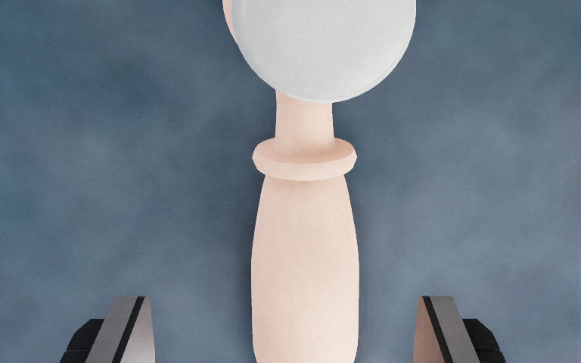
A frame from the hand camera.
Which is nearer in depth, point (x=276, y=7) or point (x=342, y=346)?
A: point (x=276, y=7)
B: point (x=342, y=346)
A
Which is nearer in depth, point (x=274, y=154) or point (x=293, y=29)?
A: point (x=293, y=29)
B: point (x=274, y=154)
A
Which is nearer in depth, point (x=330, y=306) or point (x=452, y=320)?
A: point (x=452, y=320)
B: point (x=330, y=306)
A
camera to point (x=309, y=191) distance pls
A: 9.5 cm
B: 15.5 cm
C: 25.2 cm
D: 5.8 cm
B
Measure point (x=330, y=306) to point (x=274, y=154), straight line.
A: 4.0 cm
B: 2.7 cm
A
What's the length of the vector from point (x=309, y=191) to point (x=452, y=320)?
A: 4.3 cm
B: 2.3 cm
A
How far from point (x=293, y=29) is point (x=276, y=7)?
0.5 cm
